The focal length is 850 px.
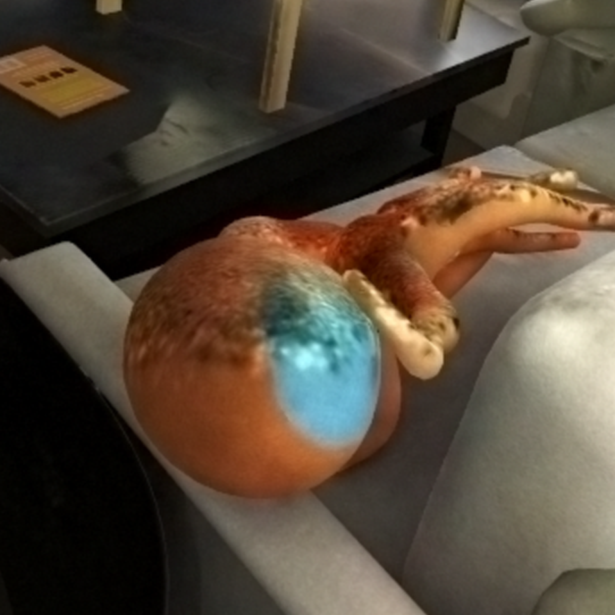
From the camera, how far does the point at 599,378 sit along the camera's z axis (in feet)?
1.609

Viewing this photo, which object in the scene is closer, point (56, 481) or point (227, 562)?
point (56, 481)

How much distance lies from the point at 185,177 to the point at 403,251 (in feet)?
1.846

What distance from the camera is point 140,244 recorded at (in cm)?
128.2

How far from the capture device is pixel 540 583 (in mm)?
590

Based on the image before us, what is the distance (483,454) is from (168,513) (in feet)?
1.379

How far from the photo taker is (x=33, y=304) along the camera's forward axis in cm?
83.4

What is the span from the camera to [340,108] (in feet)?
4.706

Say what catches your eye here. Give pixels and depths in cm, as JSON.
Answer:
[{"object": "book", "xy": [59, 88], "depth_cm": 134.1}]

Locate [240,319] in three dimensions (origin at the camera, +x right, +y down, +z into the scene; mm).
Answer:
(-41, 5, 560)

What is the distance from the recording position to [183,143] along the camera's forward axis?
1.280 meters

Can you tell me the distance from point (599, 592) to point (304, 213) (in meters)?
1.219

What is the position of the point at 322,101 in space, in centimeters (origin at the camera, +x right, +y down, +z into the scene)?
(2.4, -35.6, 144.4)

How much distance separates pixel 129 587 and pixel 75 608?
4.5 centimetres

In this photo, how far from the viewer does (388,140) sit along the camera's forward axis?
1.953m

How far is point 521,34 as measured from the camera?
1825 millimetres
